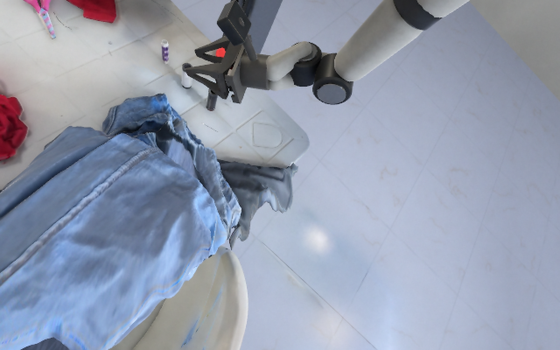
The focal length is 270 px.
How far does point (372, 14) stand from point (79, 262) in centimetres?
45.6

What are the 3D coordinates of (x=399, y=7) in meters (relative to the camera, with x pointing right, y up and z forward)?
(0.133, 0.186, 0.305)

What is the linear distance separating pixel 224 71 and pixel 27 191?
11.88 inches

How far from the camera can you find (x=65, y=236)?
0.313 meters

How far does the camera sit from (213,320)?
42.8cm

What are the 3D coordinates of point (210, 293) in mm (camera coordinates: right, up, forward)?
(-120, -205, 475)

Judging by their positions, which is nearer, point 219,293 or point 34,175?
point 34,175

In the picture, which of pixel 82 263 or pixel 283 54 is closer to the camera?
pixel 82 263

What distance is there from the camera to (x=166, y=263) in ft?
1.081

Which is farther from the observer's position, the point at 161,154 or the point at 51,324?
the point at 161,154

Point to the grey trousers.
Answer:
[263, 187]

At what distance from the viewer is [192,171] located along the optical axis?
0.479 metres

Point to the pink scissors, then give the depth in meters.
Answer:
[45, 16], 0.518 meters

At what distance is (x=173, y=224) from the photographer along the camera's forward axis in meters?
0.340

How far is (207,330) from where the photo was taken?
0.432 meters

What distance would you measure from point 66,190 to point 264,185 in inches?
12.38

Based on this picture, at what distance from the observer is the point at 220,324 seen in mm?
405

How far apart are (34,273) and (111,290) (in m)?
0.077

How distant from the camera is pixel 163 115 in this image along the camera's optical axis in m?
0.508
